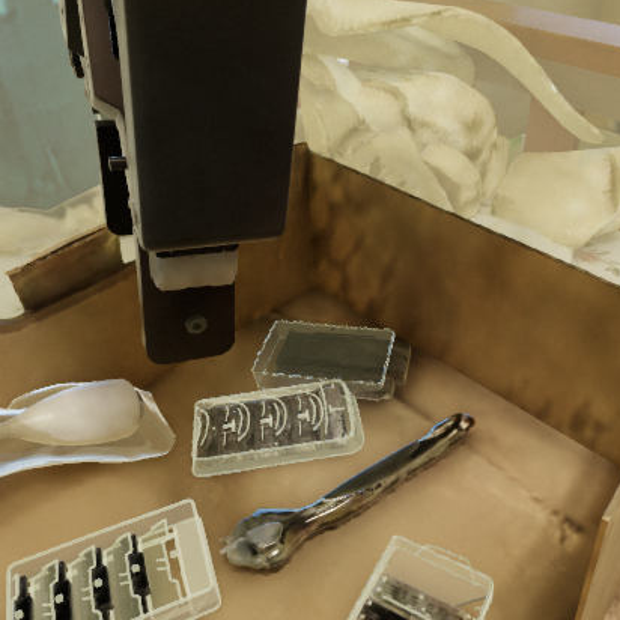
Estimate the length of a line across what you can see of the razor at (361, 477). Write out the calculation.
True span ≈ 12.7 cm
Opposite edges: (230, 560), (466, 413)
Span in the image = √((466 − 230)² + (560 − 413)²) = 278 px
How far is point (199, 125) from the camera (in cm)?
10.4
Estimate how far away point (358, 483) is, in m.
0.285
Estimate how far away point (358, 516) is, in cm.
28.8
